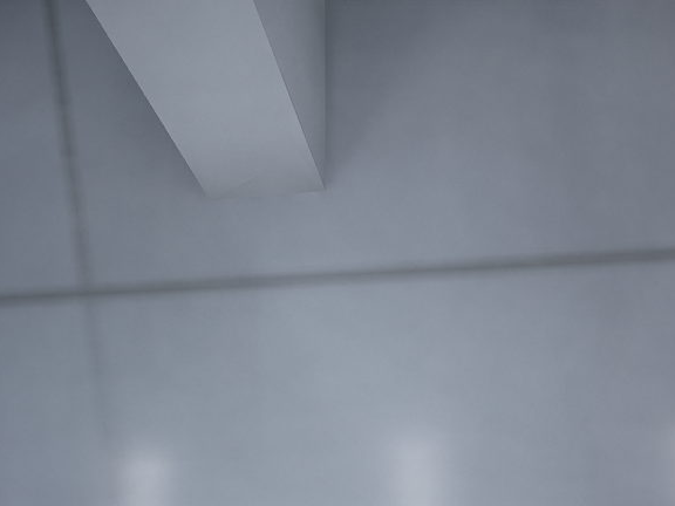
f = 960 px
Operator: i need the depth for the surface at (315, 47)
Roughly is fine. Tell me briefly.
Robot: Maybe 81 cm.
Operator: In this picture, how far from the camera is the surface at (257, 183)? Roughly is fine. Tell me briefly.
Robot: It's 79 cm away.
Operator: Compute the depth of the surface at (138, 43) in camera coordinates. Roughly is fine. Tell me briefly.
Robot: Maybe 63 cm.
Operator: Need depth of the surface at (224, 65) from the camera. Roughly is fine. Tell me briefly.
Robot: Estimated at 65 cm.
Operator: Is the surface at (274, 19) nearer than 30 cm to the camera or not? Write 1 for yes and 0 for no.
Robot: 0
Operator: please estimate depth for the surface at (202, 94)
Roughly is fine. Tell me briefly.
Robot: I'd estimate 68 cm.
